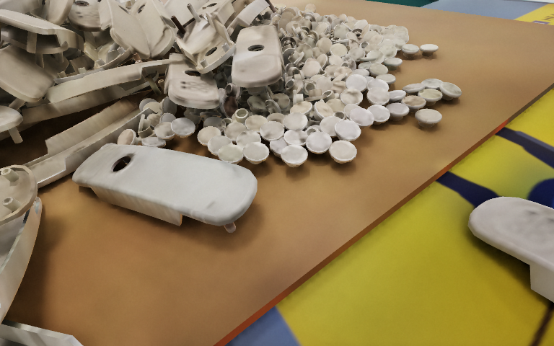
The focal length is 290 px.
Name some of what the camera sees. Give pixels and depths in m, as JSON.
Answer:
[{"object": "button", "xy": [429, 94], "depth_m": 0.145}, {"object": "white elongated plastic casing", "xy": [148, 188], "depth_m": 0.104}, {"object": "off-white plastic casing", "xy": [190, 39], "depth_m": 0.198}]

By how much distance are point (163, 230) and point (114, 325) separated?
1.32 inches

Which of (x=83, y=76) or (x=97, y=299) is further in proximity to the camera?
(x=83, y=76)

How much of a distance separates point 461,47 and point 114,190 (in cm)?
22.4

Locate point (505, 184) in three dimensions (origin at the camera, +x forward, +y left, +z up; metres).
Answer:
(0.111, -0.087, -0.005)

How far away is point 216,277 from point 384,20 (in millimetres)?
259

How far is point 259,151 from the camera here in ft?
0.40

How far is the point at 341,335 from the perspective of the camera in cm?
7.9

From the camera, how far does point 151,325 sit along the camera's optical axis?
8.2 cm

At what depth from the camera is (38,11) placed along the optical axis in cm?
19.1

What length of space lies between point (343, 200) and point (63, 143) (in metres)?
0.15

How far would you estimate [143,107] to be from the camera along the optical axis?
0.546 feet

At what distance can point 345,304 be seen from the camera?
3.34 inches

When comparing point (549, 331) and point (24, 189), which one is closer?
point (549, 331)

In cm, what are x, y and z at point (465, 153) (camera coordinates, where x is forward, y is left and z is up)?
(12.2, -7.9, 0.8)

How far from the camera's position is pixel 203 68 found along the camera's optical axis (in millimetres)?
146

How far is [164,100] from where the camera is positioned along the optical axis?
0.519ft
